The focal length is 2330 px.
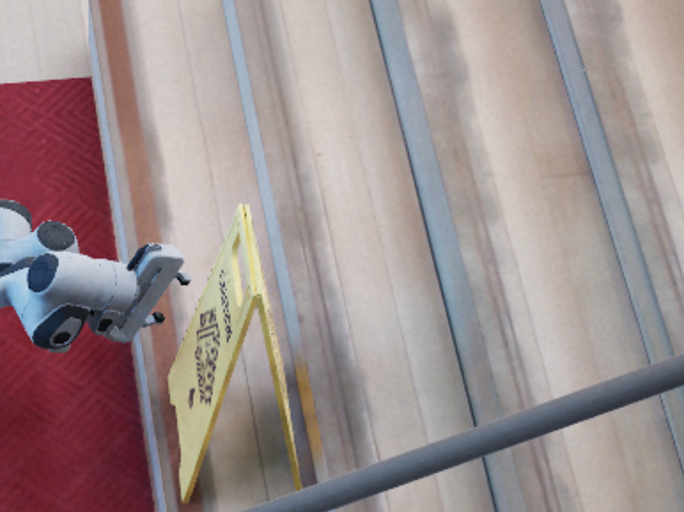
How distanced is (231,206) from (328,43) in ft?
1.39

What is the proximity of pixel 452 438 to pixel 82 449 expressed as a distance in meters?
1.55

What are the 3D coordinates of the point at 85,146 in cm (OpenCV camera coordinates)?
(-57.0, -24.5, 518.1)

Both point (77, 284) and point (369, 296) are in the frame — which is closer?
point (77, 284)

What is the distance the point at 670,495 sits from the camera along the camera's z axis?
4227 mm

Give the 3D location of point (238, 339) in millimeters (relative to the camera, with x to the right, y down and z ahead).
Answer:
(-184, 148, 4127)

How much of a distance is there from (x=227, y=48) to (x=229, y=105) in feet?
0.55

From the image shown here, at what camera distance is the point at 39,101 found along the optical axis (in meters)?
5.25

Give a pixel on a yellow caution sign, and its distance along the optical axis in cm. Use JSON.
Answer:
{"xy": [192, 394], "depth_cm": 445.2}

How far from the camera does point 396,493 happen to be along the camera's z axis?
14.332ft

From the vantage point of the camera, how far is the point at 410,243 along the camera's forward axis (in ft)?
15.51

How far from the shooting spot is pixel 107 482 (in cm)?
466.2

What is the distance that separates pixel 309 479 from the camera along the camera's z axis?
4.54 m

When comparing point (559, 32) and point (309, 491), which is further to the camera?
point (559, 32)

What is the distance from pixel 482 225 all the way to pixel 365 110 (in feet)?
1.63

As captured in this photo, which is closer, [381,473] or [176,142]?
[381,473]

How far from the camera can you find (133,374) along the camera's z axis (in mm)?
4824

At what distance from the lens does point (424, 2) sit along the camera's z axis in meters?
4.91
